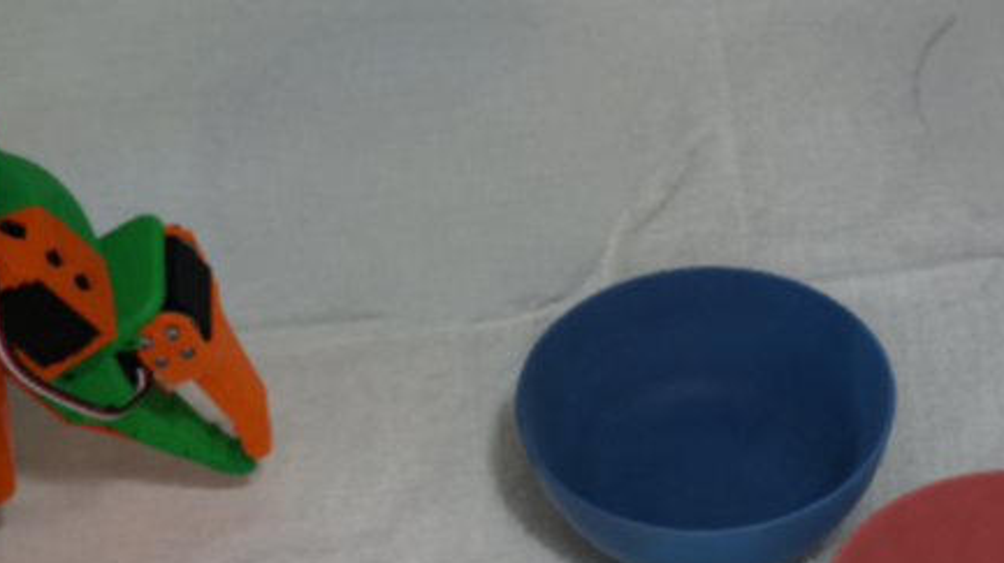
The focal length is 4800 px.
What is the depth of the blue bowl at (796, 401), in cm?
161.3
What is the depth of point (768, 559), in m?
1.585
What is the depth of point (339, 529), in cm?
162.9
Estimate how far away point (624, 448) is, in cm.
164.9
